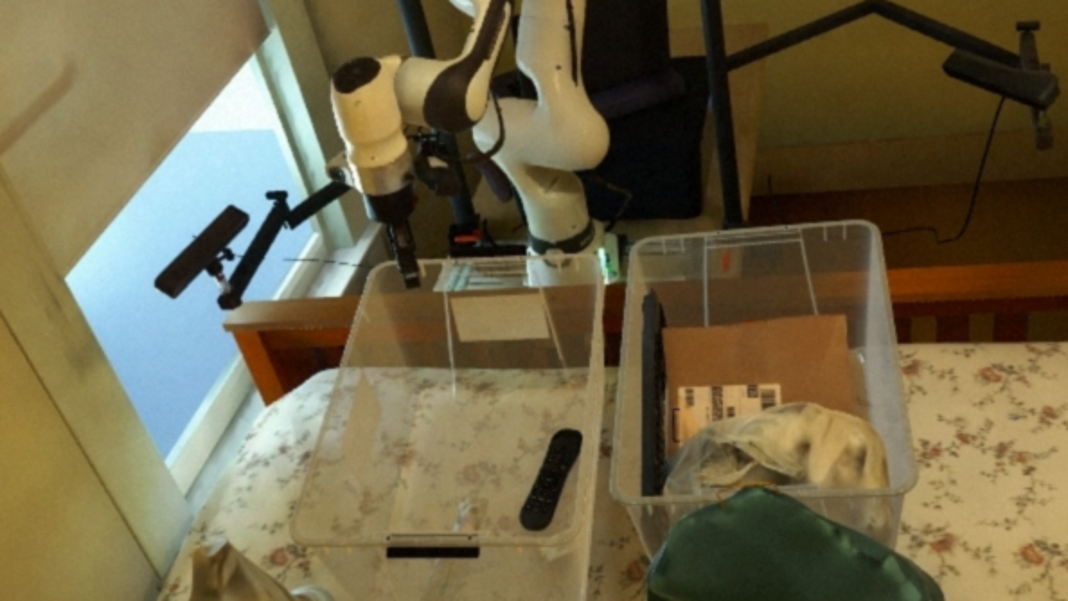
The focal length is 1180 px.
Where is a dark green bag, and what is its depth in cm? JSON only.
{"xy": [759, 600], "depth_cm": 134.9}
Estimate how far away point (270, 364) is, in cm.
223.3
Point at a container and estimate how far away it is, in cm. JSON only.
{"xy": [430, 387], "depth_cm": 206.7}
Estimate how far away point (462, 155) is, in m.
3.508
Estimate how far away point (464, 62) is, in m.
1.637
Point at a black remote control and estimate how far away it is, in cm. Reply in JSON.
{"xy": [556, 461], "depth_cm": 187.7}
